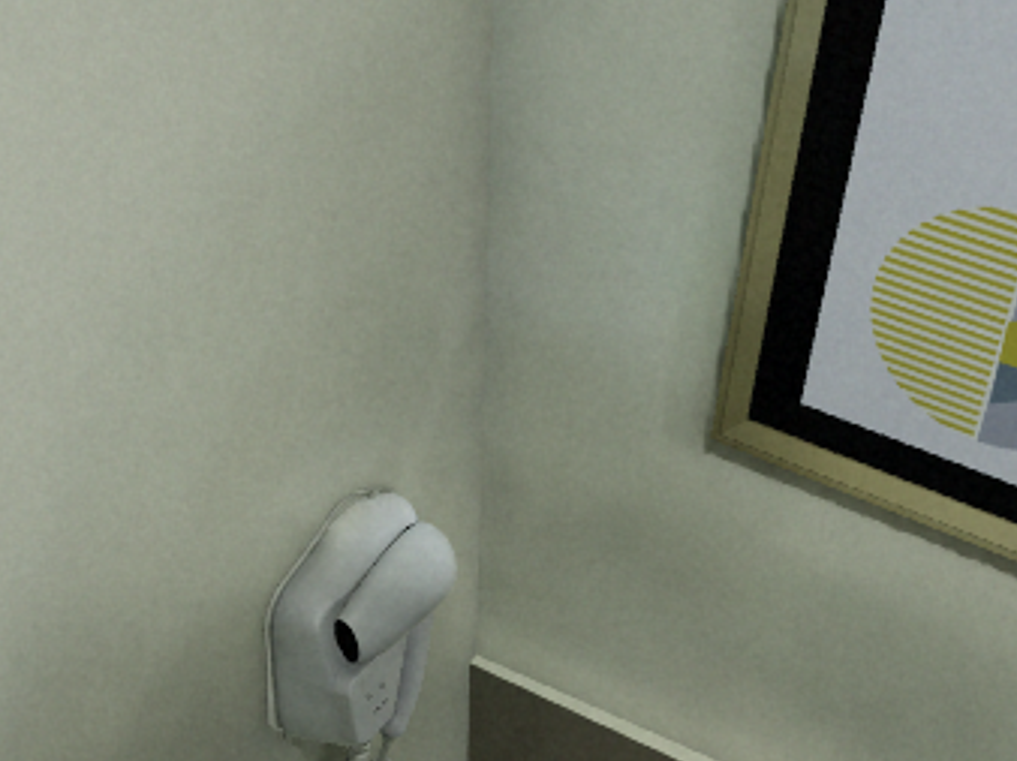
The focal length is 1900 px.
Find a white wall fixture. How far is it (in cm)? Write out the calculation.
Pixel: (329, 684)
Endpoints: (327, 742), (350, 502)
Span in pixels = sqrt((350 - 327)^2 + (742 - 502)^2) = 241 px
Physical span: about 20.8 cm
Depth = focal length * physical span / span in pixels = 1900 * 20.8 / 241 = 164.0 cm
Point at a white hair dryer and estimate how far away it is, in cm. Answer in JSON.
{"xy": [380, 597], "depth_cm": 157.1}
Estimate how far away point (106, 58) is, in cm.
114.7
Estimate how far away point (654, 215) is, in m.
1.56
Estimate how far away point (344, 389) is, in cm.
154.7
